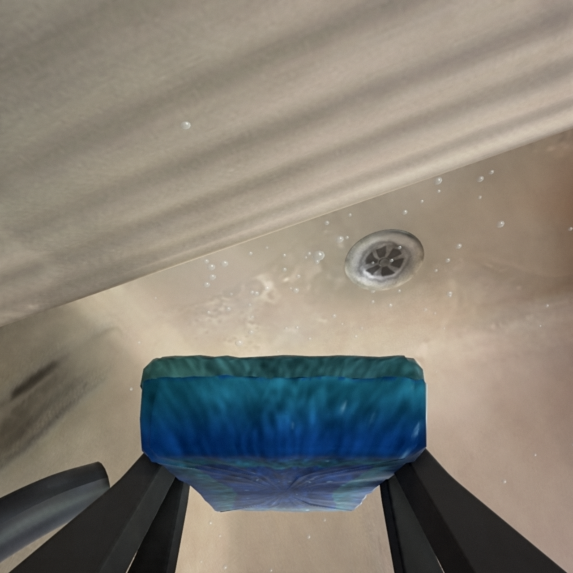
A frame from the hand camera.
Camera-wise, the spot at [336, 294] or the spot at [221, 438], which is closer?
[A] the spot at [336, 294]
[B] the spot at [221, 438]
B
Does the gap between the lens and the spot at [335, 555] exceed 50 cm?
[A] Yes
[B] No
B
What's the distance from my viewpoint to the spot at [362, 540]?
[A] 20.6 cm
[B] 34.4 cm
B
